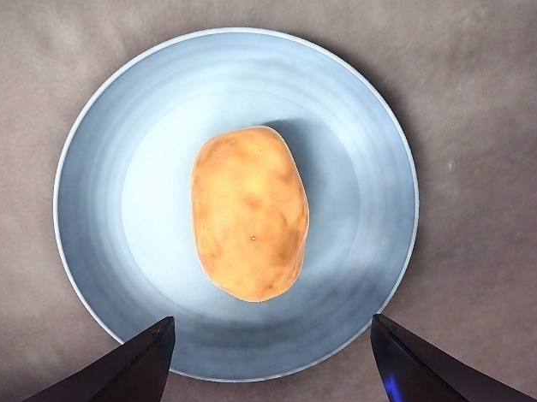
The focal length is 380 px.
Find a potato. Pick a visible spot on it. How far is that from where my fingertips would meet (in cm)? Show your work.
Where the fingertips would meet: pixel (274, 331), depth: about 12.8 cm
Potato: pixel (253, 216), depth: about 17.3 cm
Ahead = object depth - fingertip depth = 17.3 - 12.8 = 4.5 cm
Right of the fingertips: about -1.1 cm
Down from the fingertips: about -3.7 cm
Distance = sqrt(ahead^2 + right^2 + down^2) = sqrt(4.5^2 + (-1.1)^2 + (-3.7)^2) = 5.9 cm
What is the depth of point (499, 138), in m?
0.245
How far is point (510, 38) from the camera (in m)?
0.232
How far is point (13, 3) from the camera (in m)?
0.195
